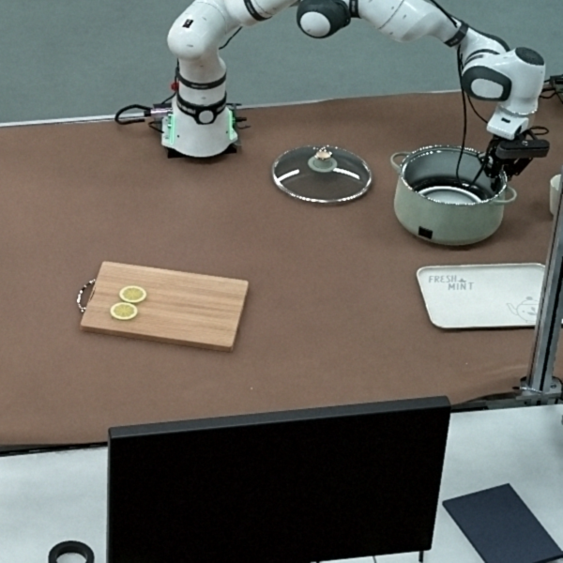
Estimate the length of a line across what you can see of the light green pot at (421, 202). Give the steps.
True size ≈ 27.3 cm
Edge pixels: (394, 199), (513, 189)
Apparent size = √((513 - 394)² + (199 - 189)²) = 119 px
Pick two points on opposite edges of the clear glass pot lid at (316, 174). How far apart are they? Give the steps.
True size ≈ 24.4 cm
Edge pixels: (271, 174), (372, 174)
Apparent size = 372 - 271 = 101 px
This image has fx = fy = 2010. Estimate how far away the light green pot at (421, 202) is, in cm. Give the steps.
Distance from the camera = focal length × true size / apparent size = 2010 × 27.3 / 119 = 461.1 cm
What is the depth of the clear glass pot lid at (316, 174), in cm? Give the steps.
Distance from the camera = focal length × true size / apparent size = 2010 × 24.4 / 101 = 485.6 cm
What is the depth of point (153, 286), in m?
4.481
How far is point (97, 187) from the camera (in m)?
4.832
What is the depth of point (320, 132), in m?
5.031
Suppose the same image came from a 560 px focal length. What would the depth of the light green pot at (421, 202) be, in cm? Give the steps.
Distance from the camera = focal length × true size / apparent size = 560 × 27.3 / 119 = 128.5 cm
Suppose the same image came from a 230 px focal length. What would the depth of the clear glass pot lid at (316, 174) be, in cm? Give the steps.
Distance from the camera = focal length × true size / apparent size = 230 × 24.4 / 101 = 55.6 cm
